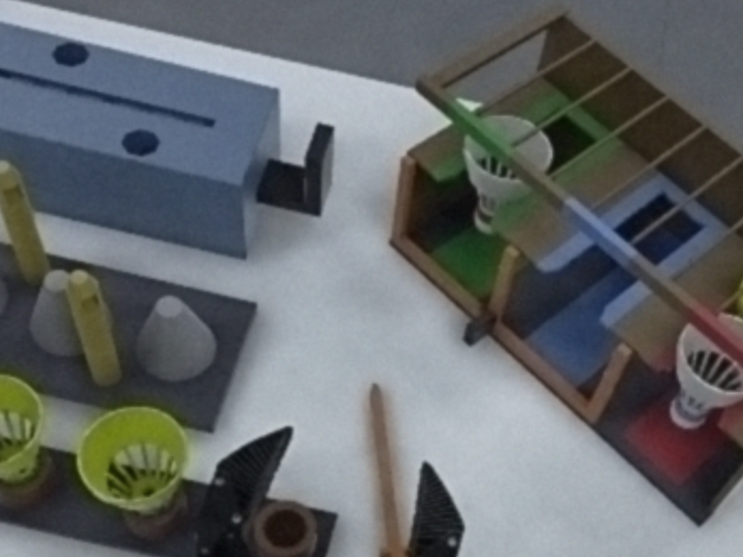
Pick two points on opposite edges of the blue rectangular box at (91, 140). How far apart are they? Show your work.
Physical size: about 13.8 cm
Edges: (72, 220), (113, 49)
Size in the image = sqrt((113 - 72)^2 + (220 - 49)^2) = 176 px
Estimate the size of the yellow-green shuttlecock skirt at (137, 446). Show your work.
Physical size: about 6.8 cm
Edges: (109, 503), (156, 409)
Size in the image = sqrt((156 - 109)^2 + (503 - 409)^2) = 105 px
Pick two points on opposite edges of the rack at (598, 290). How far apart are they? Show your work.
Physical size: about 23.0 cm
Edges: (524, 367), (714, 126)
Size in the image = sqrt((714 - 524)^2 + (367 - 126)^2) = 307 px
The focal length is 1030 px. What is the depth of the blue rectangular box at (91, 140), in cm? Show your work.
Depth = focal length * physical size / size in the image = 1030 * 13.8 / 176 = 80.8 cm
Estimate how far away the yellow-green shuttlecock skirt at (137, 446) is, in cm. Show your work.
Depth = focal length * physical size / size in the image = 1030 * 6.8 / 105 = 66.7 cm
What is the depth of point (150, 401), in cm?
75.2
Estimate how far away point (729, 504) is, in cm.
80.1
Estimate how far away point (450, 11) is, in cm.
225.0
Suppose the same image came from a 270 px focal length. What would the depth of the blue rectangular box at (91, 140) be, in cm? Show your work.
Depth = focal length * physical size / size in the image = 270 * 13.8 / 176 = 21.2 cm
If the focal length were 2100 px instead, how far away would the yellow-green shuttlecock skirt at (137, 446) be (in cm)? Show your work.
Depth = focal length * physical size / size in the image = 2100 * 6.8 / 105 = 136.0 cm
